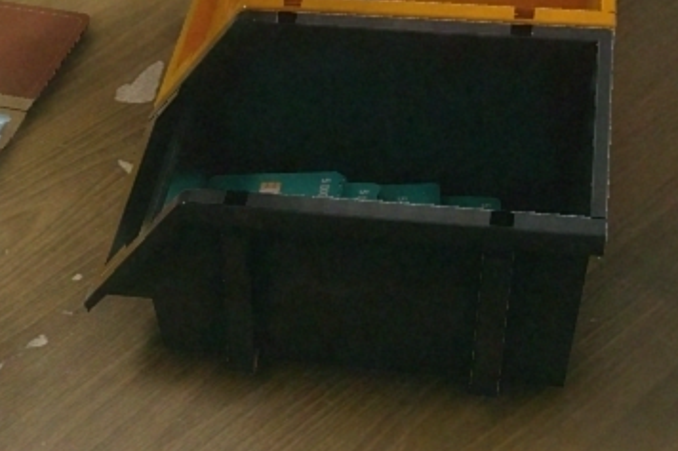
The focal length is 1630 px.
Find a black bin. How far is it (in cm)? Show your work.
Location: (326, 297)
Endpoints: (340, 365), (359, 15)
Size in pixels = √((359 - 340)² + (365 - 15)²) = 351 px
Actual size ≈ 13.4 cm
Depth = focal length · actual size / size in pixels = 1630 · 13.4 / 351 = 62.2 cm
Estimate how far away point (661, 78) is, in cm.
70.9
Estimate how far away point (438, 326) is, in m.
0.576
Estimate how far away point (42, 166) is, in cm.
70.0
